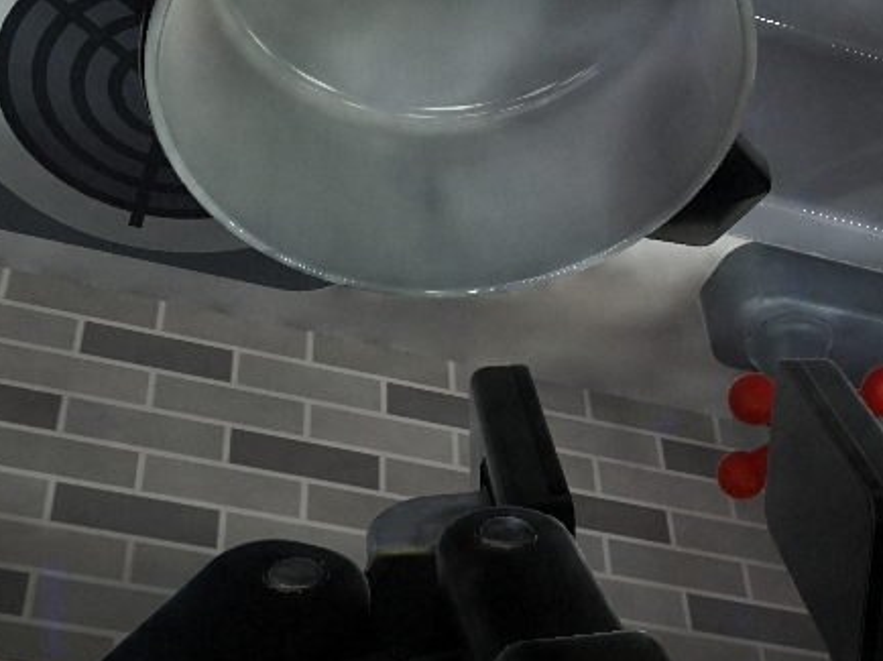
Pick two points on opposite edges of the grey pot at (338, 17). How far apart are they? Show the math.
True size ≈ 12.5 cm
Opposite edges: (138, 50), (756, 50)
Apparent size = 756 - 138 = 618 px
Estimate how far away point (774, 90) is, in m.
0.430
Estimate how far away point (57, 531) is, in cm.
37.3
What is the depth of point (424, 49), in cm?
36.3
